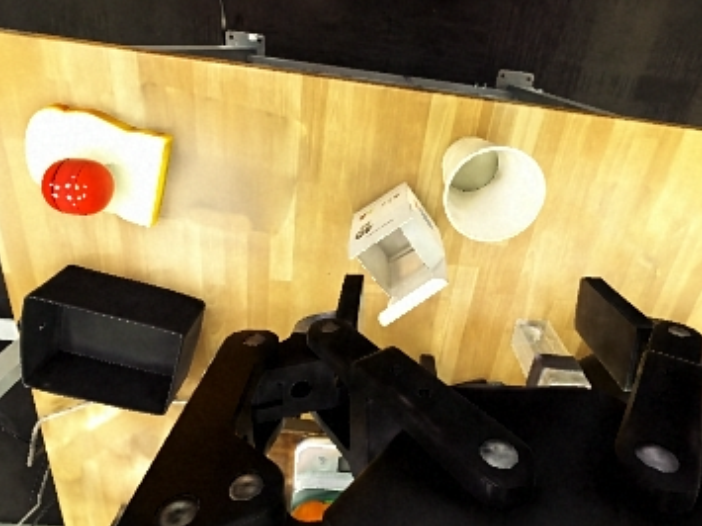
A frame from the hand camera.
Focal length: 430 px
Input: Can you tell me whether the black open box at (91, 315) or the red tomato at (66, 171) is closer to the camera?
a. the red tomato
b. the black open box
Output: a
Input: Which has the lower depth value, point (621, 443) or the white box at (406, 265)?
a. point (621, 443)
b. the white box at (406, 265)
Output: a
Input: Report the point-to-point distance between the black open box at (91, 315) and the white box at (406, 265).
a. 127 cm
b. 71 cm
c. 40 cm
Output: c
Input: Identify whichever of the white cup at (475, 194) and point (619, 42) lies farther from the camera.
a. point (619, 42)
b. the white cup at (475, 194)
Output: a
